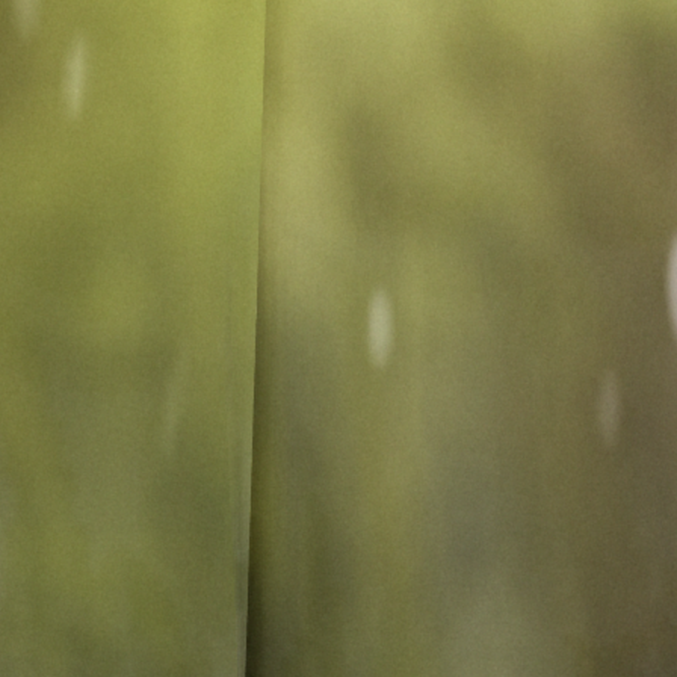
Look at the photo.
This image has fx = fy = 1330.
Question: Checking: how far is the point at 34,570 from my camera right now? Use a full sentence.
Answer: From where the picture was taken, the point at 34,570 is about 9.3 cm away.

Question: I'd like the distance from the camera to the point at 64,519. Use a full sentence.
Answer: The distance from the camera to the point at 64,519 comes out to 9.3 cm.

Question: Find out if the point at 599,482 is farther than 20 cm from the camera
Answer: no

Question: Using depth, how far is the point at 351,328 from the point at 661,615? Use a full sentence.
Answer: Measured in 3D, the distance from the point at 351,328 to the point at 661,615 is 3.1 cm.

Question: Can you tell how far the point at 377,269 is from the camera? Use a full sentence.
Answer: The point at 377,269 is at a depth of 10.6 cm.

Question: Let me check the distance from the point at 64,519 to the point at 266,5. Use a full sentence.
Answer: The vector from the point at 64,519 to the point at 266,5 has a length of 4.8 cm.

